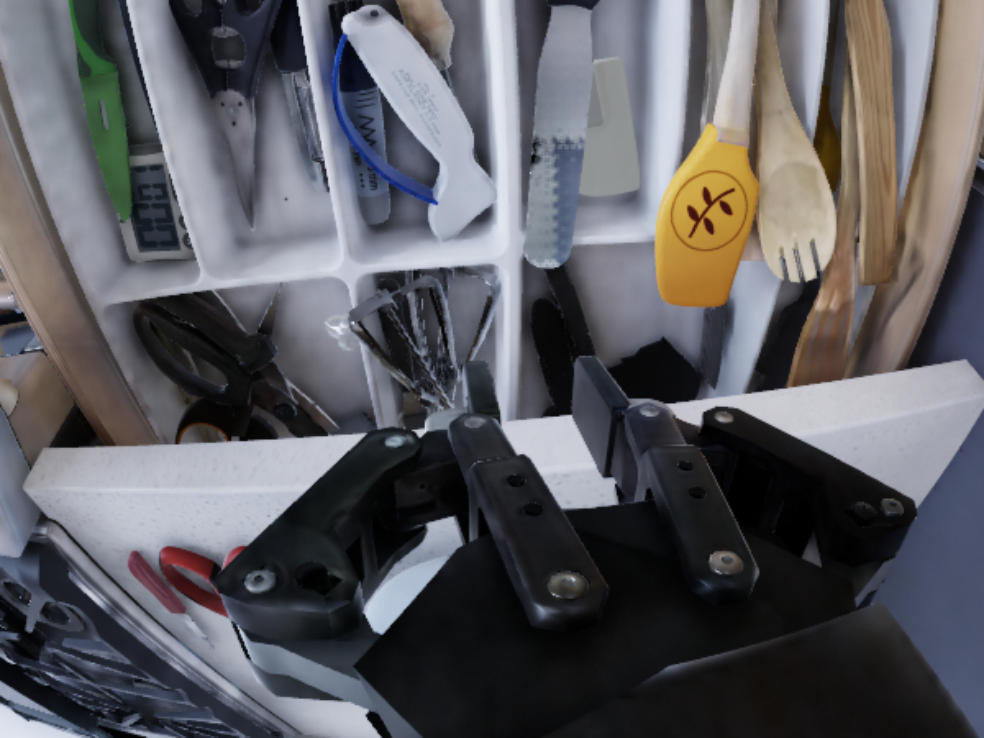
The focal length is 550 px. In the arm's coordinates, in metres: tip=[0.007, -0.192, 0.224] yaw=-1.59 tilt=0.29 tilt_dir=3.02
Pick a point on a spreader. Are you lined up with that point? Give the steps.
Spreader: at (546, 228)
Where the gripper would land: (484, 188)
Error right in the image ≈ 0.034 m
Error up in the image ≈ -0.016 m
Image right, in the arm's axes = (cos(yaw), sin(yaw)) = (cos(-1.59), sin(-1.59)) = (-0.019, -1.000)
Image up, in the arm's axes = (-sin(yaw), cos(yaw)) = (1.000, -0.019)
Move = error right × image right + error up × image up = 0.034 × (-0.019, -1.000) + (-0.016) × (1.000, -0.019) = (-0.017, -0.034) m
New position = tip + move = (0.007, -0.192) + (-0.017, -0.034) = (-0.010, -0.226) m
Length of the move = √((-0.017)² + (-0.034)²) = 0.038 m
Lined up (within 0.02 m)? 0.038 ≥ 0.02, so no
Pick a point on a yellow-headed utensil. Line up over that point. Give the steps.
Yellow-headed utensil: at (689, 209)
Where the gripper would land: (484, 188)
Error right in the image ≈ 0.114 m
Error up in the image ≈ 0.002 m
Image right, in the arm's axes = (cos(yaw), sin(yaw)) = (cos(-1.59), sin(-1.59)) = (-0.019, -1.000)
Image up, in the arm's axes = (-sin(yaw), cos(yaw)) = (1.000, -0.019)
Move = error right × image right + error up × image up = 0.114 × (-0.019, -1.000) + 0.002 × (1.000, -0.019) = (0.000, -0.114) m
New position = tip + move = (0.007, -0.192) + (0.000, -0.114) = (0.007, -0.306) m
Length of the move = √(0.000² + (-0.114)²) = 0.114 m
Lined up to begin with (within 0.02 m)? 0.114 ≥ 0.02, so no
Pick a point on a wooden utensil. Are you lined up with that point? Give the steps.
Wooden utensil: at (866, 30)
Where the gripper would land: (484, 188)
Error right in the image ≈ 0.240 m
Error up in the image ≈ 0.126 m
Image right, in the arm's axes = (cos(yaw), sin(yaw)) = (cos(-1.59), sin(-1.59)) = (-0.019, -1.000)
Image up, in the arm's axes = (-sin(yaw), cos(yaw)) = (1.000, -0.019)
Move = error right × image right + error up × image up = 0.240 × (-0.019, -1.000) + 0.126 × (1.000, -0.019) = (0.121, -0.242) m
New position = tip + move = (0.007, -0.192) + (0.121, -0.242) = (0.128, -0.434) m
Length of the move = √(0.121² + (-0.242)²) = 0.271 m
Lined up (within 0.02 m)? 0.271 ≥ 0.02, so no
